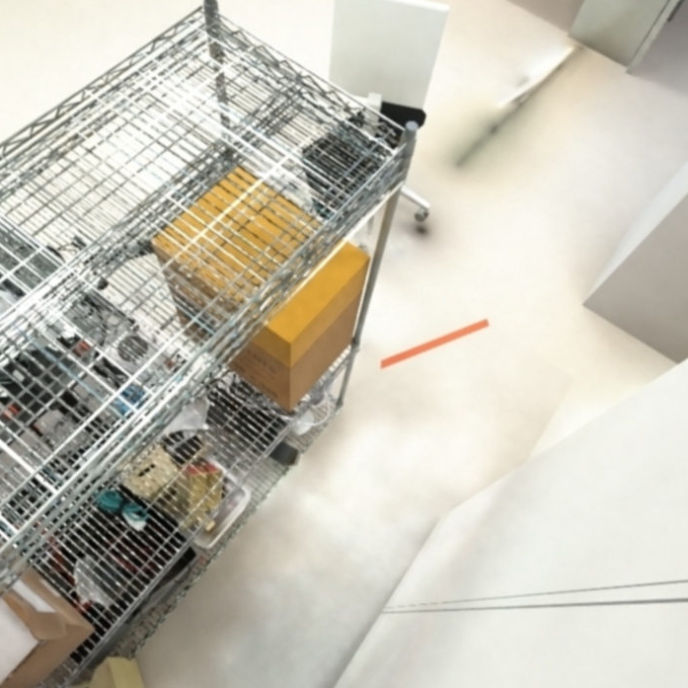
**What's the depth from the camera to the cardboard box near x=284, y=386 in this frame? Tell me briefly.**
About 1.57 m.

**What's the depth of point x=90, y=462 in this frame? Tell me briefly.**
About 0.77 m.

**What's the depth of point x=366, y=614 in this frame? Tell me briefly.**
About 2.13 m.

